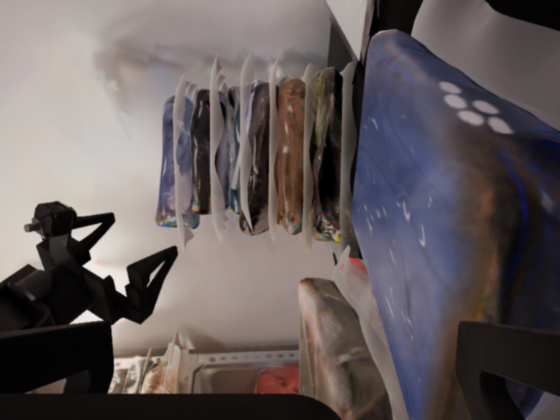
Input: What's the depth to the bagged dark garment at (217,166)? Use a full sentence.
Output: The range from the camera to the bagged dark garment at (217,166) is 600 mm.
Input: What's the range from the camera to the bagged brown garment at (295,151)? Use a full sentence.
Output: In camera coordinates, the bagged brown garment at (295,151) has a depth of 556 mm.
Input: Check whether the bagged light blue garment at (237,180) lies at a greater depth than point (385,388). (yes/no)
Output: yes
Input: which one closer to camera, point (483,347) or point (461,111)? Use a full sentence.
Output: Measured from the camera, the closer of point (483,347) and point (461,111) is point (483,347).
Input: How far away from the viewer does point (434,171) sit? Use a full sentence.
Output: The depth of point (434,171) is 205 mm.
